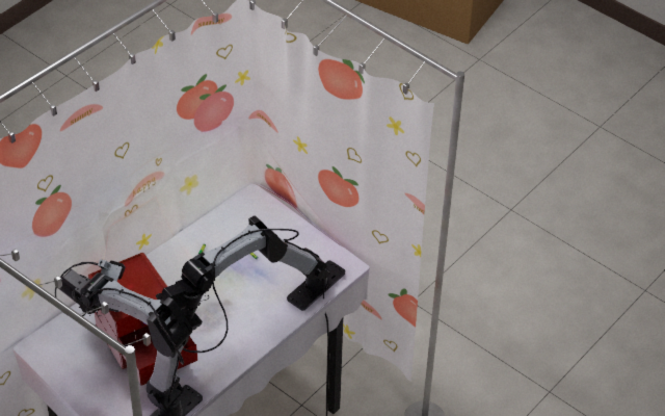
Operator: Estimate how far from the lens the surface at (556, 325) is.
Robot: 562 centimetres
Operator: Report the depth value at the surface at (280, 235).
Robot: 490 centimetres
Operator: I'd like to know which is nearer the camera: the surface at (453, 271) or the surface at (294, 336).
Robot: the surface at (294, 336)
